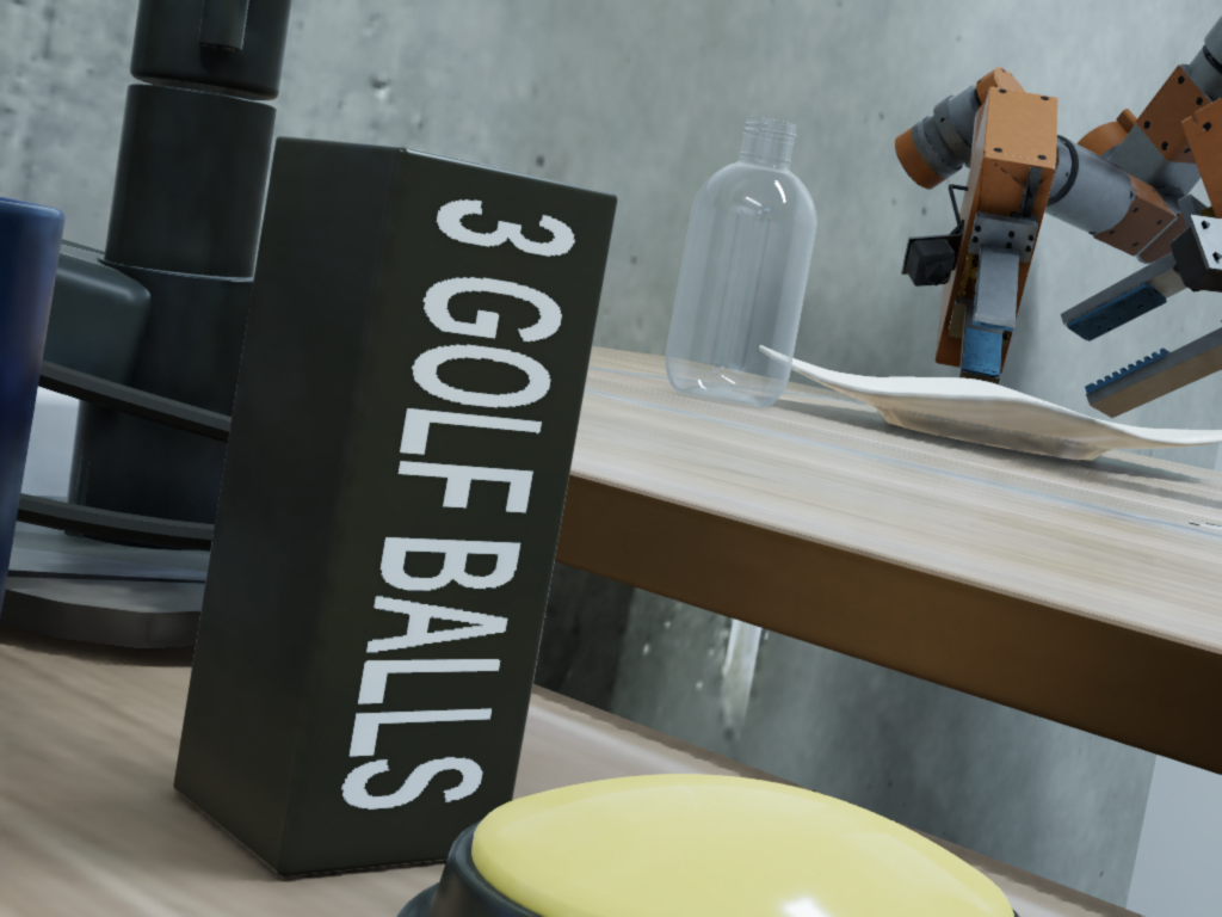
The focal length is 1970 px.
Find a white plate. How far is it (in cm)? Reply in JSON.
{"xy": [1051, 432], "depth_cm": 95.1}
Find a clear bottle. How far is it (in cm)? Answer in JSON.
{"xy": [763, 274], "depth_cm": 94.5}
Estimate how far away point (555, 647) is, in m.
1.432
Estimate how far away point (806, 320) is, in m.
1.570
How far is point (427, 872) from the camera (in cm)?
32.9
